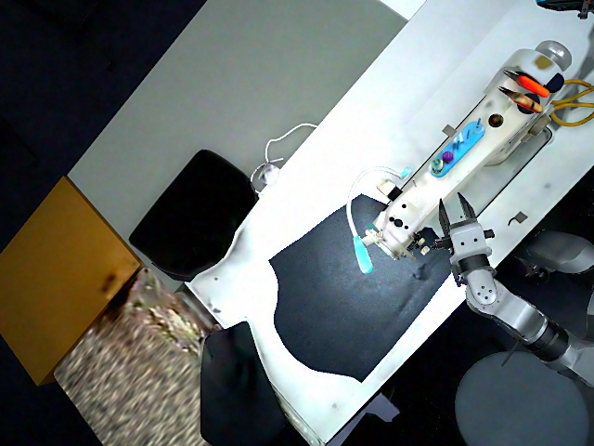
Between the black rounded slab seen at 199,206 and point 43,298, the lens is nearest to the black rounded slab seen at 199,206.
Between the thread snips seen at 526,102 and point 413,405, the lens is nearest to the thread snips seen at 526,102.
Between the blue bobbin rack seen at 471,137 and point 52,224, the lens is nearest to the blue bobbin rack seen at 471,137.
Between point 311,60 and the cyan lamp seen at 360,256, the lens is nearest to the cyan lamp seen at 360,256.
